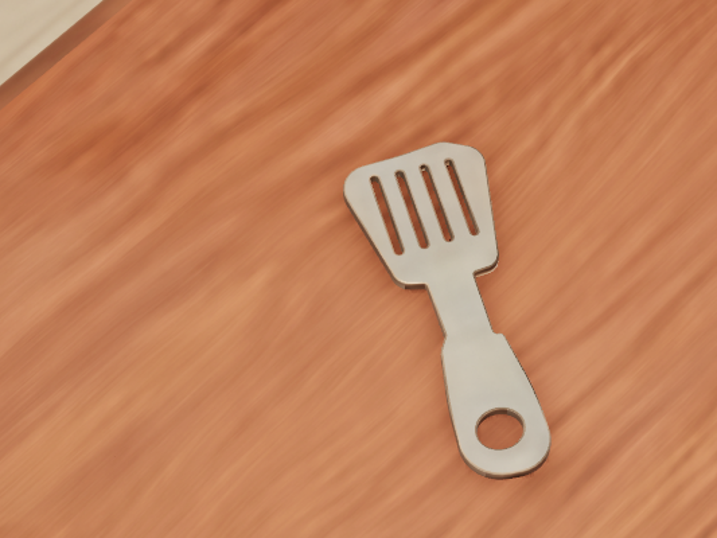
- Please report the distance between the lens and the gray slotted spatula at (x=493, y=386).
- 896 mm
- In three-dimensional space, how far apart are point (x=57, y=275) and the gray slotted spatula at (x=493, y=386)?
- 119 mm
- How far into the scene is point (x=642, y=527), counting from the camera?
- 881 mm
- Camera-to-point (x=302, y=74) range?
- 947 mm
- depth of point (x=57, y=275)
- 915 mm
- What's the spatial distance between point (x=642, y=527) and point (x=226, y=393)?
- 112 mm
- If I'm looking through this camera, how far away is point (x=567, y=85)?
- 946 mm
